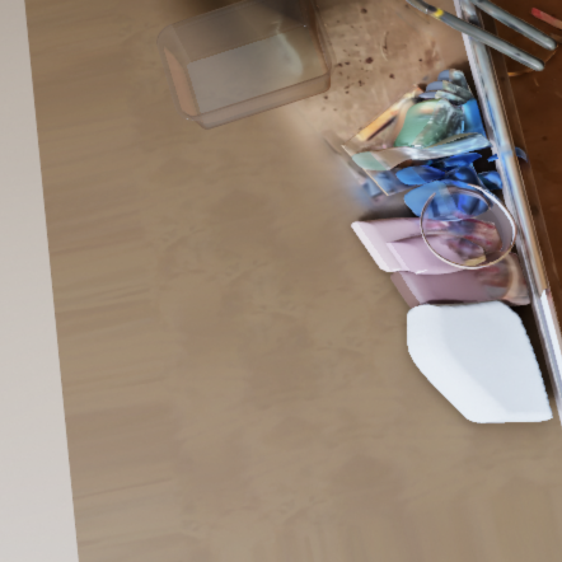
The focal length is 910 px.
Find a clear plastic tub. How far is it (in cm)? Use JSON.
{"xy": [248, 59], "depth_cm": 101.1}
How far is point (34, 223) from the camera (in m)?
0.980
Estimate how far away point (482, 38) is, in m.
0.947
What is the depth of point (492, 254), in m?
0.915
